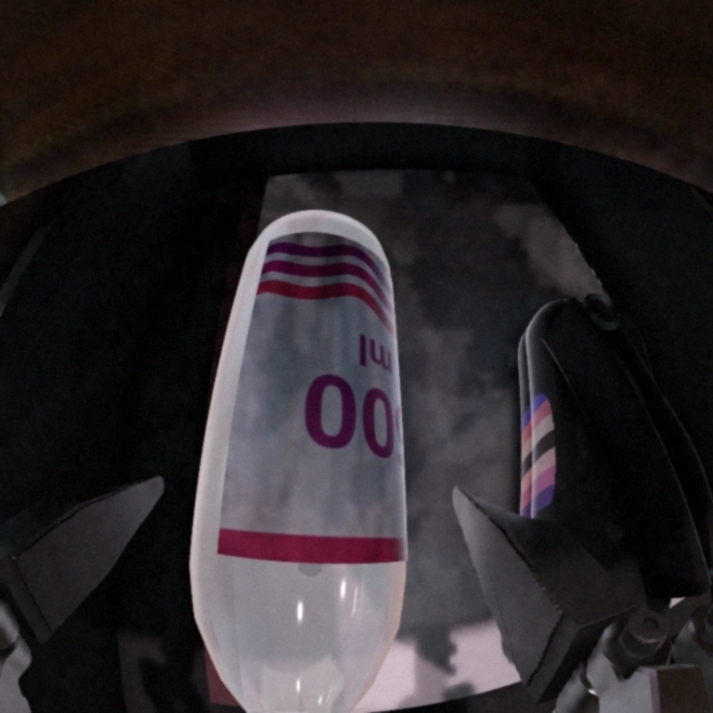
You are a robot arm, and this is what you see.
Tell me if the tool tip is pointed at the spot at pixel column 213, row 384 with no more than 1.3 in of miss.
a) No b) Yes
a) No
Operator question: how far should I jog the arm left/right and up/down to center on the spot at pixel column 516, row 379?
a) 3.6 in to the right, 0.8 in up b) 3.6 in to the right, 0.8 in down c) 3.6 in to the left, 0.8 in down d) 3.6 in to the left, 0.8 in up
a) 3.6 in to the right, 0.8 in up
displacement to the spot at pixel column 525, row 149, fingertip origin, gripper axes
a) 6.4 in to the left, 8.0 in up, 6.9 in forward b) 6.4 in to the left, 8.0 in down, 6.9 in forward c) 6.4 in to the right, 8.0 in up, 6.9 in forward d) 6.4 in to the right, 8.0 in down, 6.9 in forward
c) 6.4 in to the right, 8.0 in up, 6.9 in forward
